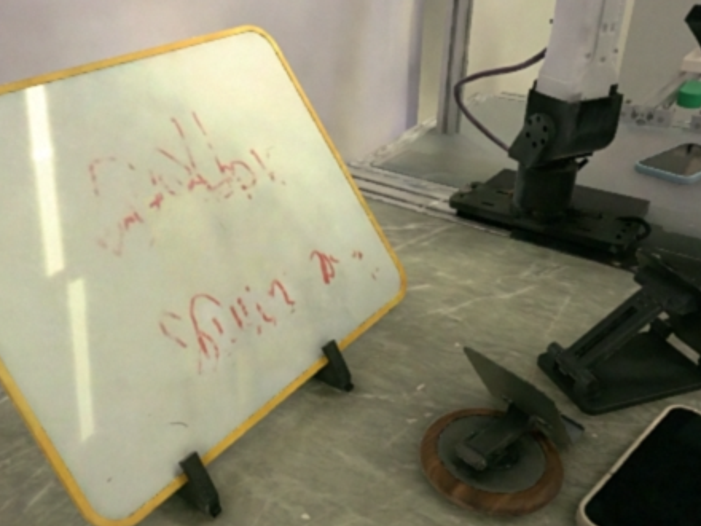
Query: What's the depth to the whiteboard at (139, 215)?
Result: 453mm
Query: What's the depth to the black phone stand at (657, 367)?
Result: 554mm
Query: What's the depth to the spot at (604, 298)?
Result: 656mm
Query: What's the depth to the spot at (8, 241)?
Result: 388mm
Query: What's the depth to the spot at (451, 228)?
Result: 782mm
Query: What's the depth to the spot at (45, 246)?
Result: 403mm
